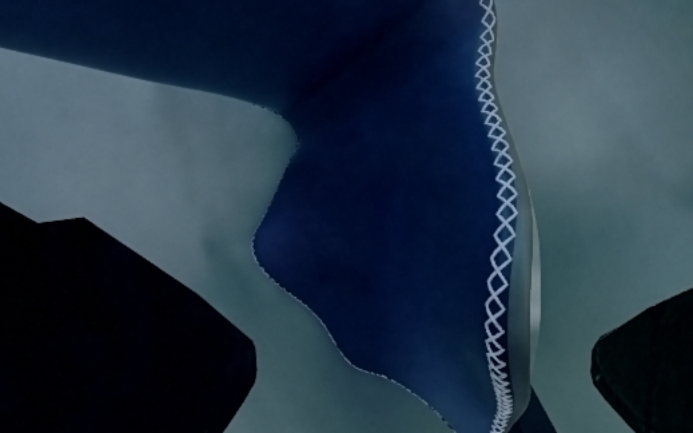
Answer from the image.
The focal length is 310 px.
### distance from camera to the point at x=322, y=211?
18.0 inches

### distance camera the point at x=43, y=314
1.5 inches

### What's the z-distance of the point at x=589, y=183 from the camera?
16.1 inches

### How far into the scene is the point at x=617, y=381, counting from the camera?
2.3 inches

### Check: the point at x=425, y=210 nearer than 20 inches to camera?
Yep

